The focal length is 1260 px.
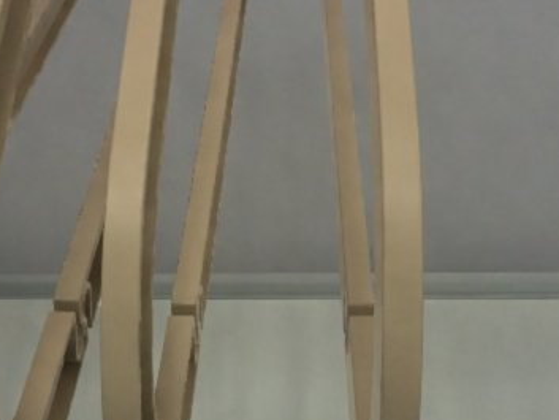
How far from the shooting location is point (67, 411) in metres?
0.22

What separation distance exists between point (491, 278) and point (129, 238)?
0.66 m

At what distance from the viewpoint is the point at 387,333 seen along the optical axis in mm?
145

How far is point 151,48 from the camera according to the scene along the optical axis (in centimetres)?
16.7

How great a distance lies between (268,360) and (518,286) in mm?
176

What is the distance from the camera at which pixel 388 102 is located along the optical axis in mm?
152

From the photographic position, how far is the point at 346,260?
9.09 inches

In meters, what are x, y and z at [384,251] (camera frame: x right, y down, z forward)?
(0.012, 0.005, 0.145)

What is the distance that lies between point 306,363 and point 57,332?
1.654 ft

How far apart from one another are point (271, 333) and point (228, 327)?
26 millimetres

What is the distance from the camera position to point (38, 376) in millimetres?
205

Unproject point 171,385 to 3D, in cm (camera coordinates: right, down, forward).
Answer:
(-1.8, 2.9, 20.8)

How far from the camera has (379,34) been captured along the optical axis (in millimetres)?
159

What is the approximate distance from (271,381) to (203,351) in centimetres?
4.8

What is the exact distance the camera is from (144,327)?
0.538ft

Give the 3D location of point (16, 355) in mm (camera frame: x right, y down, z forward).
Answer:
(-150, 83, 719)

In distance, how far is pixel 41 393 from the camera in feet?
0.66
